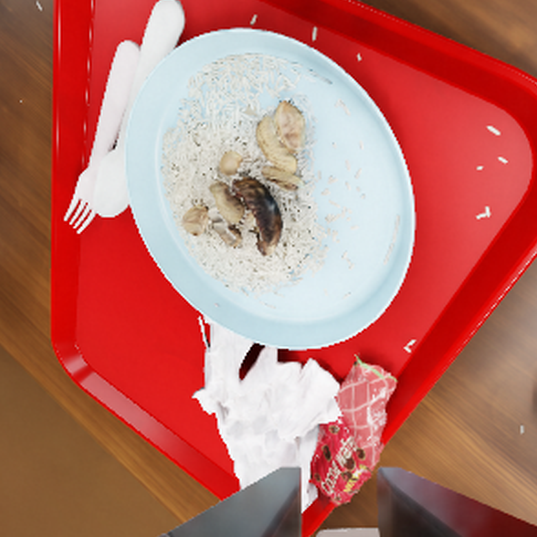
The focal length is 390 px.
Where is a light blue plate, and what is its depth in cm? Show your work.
Position in the image: (386, 201)
Edges: (194, 38), (345, 339)
Size in the image = √((345 − 194)² + (339 − 38)²) = 337 px
True size ≈ 18.5 cm
Depth = focal length × true size ÷ size in the image = 390 × 18.5 ÷ 337 = 21.4 cm
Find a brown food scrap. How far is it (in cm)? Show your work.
Position in the image: (256, 192)
Edges: (242, 179), (276, 246)
Size in the image = √((276 − 242)² + (246 − 179)²) = 75 px
True size ≈ 4.2 cm
Depth = focal length × true size ÷ size in the image = 390 × 4.2 ÷ 75 = 21.8 cm
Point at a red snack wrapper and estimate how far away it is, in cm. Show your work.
Position in the image: (362, 397)
Edges: (330, 421), (383, 445)
Size in the image = √((383 − 330)² + (445 − 421)²) = 58 px
True size ≈ 3.8 cm
Depth = focal length × true size ÷ size in the image = 390 × 3.8 ÷ 58 = 25.6 cm
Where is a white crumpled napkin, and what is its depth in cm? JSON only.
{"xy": [300, 399], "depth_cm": 26.1}
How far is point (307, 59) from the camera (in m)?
0.191
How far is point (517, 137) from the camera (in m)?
0.173
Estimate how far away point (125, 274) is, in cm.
32.4
